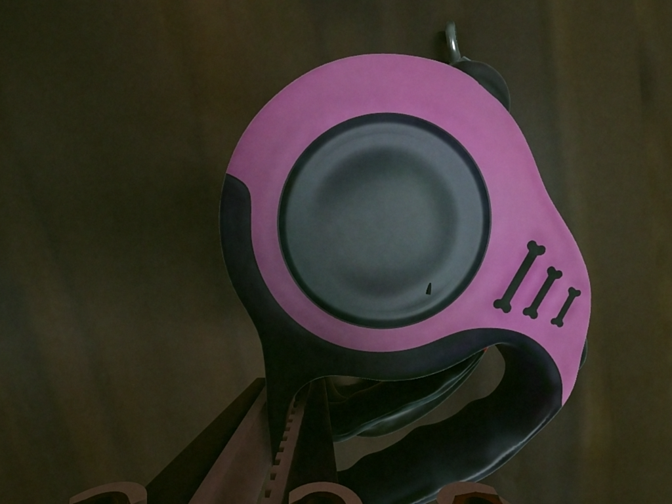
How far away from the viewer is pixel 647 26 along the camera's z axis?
0.548ft

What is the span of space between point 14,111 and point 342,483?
0.795ft

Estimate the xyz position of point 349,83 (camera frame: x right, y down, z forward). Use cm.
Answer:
(0.3, -3.6, 6.8)

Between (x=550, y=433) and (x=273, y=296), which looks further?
(x=550, y=433)

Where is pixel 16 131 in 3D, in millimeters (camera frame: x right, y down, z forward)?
(-176, -66, 174)

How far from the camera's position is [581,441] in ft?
0.639

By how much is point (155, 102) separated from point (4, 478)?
0.818 feet

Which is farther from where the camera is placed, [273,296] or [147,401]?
[147,401]

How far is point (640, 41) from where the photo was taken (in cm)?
16.8

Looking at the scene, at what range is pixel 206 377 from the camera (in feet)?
0.625

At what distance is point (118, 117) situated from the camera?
17.3 cm

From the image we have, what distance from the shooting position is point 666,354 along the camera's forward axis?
18.8cm

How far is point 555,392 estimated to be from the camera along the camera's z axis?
82 millimetres

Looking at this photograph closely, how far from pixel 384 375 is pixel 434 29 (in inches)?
6.99

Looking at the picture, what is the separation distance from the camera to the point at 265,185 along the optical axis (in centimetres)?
7.0

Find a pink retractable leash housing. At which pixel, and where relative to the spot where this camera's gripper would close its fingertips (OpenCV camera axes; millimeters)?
(423, 206), offset (34, -60, -26)

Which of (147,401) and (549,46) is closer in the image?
(549,46)

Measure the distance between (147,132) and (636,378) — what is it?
0.317 metres
